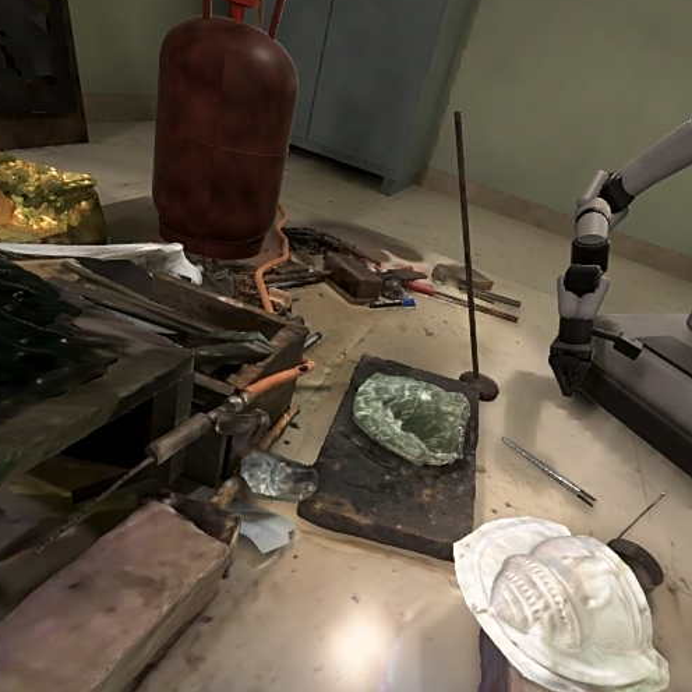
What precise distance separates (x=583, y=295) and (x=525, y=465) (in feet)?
1.04

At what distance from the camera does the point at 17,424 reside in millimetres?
423

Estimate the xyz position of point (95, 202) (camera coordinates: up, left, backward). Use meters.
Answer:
(0.335, 0.588, -1.345)

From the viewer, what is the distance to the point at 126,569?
519 millimetres

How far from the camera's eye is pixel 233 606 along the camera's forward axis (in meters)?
0.60

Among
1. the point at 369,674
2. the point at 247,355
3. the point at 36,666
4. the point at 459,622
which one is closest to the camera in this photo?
the point at 36,666

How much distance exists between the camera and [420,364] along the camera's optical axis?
1.19m

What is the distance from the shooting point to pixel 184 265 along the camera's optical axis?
3.366 feet

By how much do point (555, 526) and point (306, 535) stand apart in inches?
13.14

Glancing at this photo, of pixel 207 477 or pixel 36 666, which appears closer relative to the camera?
pixel 36 666

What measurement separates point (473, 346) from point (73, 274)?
2.414 feet

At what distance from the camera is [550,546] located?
629 millimetres

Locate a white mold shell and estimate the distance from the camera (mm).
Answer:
(558, 603), 550 mm

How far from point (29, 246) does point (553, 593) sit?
0.94 metres

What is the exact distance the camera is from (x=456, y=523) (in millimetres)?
735

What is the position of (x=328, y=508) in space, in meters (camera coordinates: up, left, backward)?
(-0.215, 0.021, -0.707)

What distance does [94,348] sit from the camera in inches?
20.75

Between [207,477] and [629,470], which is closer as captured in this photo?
[207,477]
